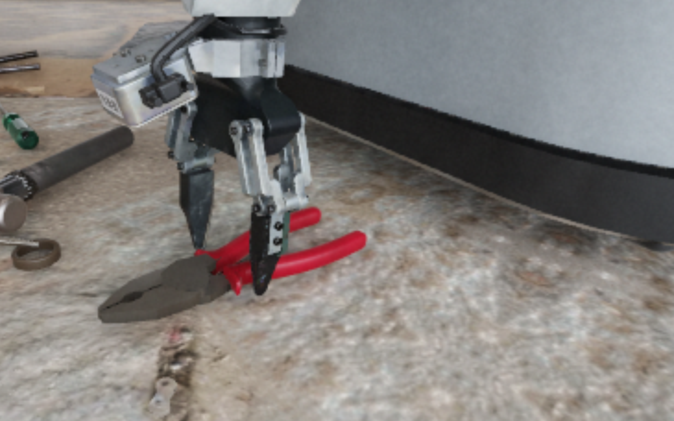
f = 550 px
Measure the hammer @ column 6, row 213 to the green handled screwdriver @ column 19, row 132, straight line.
[a] 51 cm [b] 32 cm [c] 21 cm
[c] 21 cm

Compute the depth of the green handled screwdriver @ column 19, row 132 in camera coordinates.
[a] 102 cm [b] 54 cm [c] 361 cm [d] 192 cm
[b] 54 cm

Which one's nearer, the red handled pliers @ column 150, row 303 or the hammer @ column 6, row 213?
[a] the red handled pliers [b] the hammer
[a] the red handled pliers

the depth at the spot at pixel column 128, row 202?
[a] 75 cm [b] 46 cm
[b] 46 cm

Next, the distance between the spot at pixel column 630, row 229 and the red handled pliers @ column 150, row 303.
[a] 17 cm [b] 6 cm [c] 29 cm [d] 10 cm
[c] 29 cm

